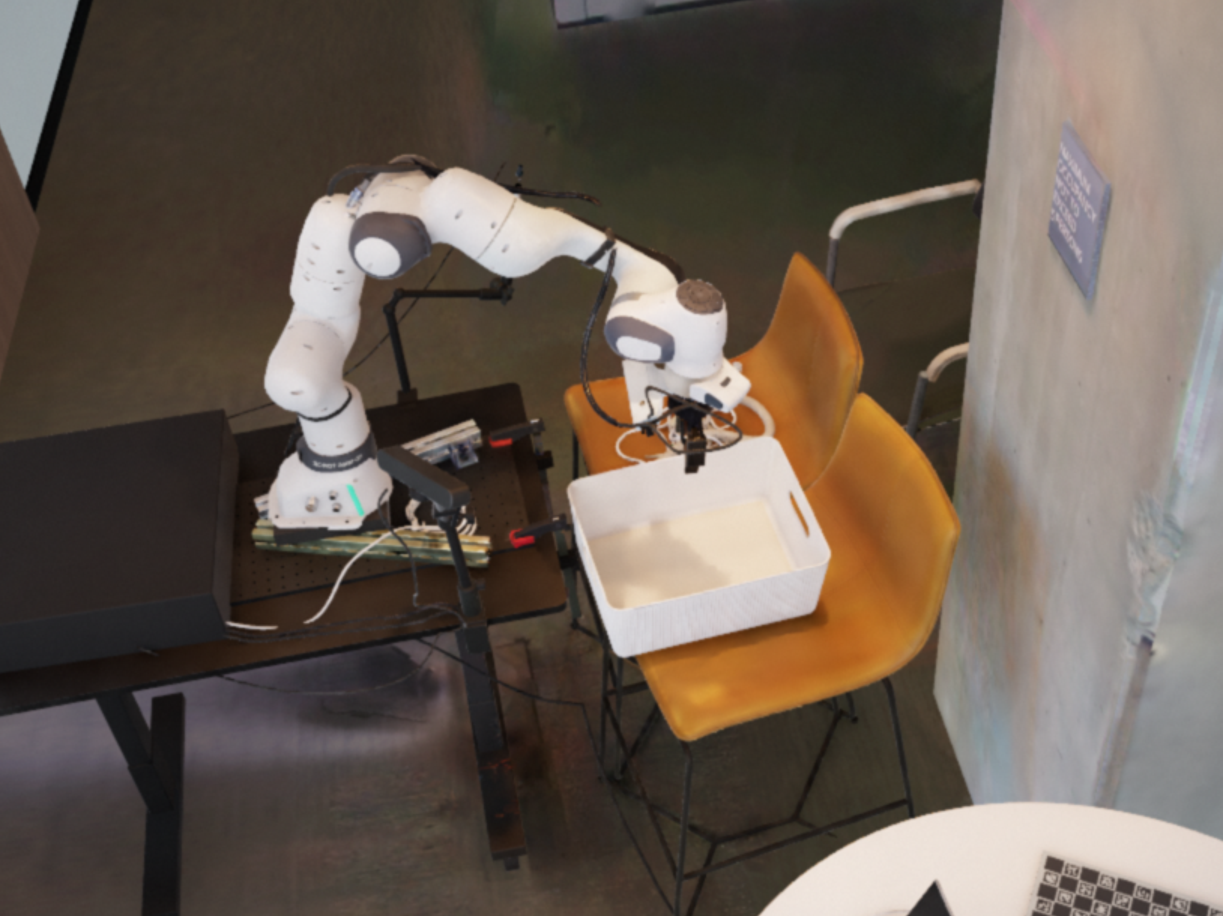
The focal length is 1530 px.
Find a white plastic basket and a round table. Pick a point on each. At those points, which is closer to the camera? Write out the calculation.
White plastic basket: pixel (655, 541), depth ≈ 275.0 cm
Round table: pixel (911, 855), depth ≈ 188.7 cm
Comparison: 188.7 < 275.0
Closer to the camera: round table
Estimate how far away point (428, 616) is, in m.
2.590
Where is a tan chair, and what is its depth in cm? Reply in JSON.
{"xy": [742, 679], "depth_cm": 252.6}
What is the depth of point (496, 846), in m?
3.068
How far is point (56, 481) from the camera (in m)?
2.784
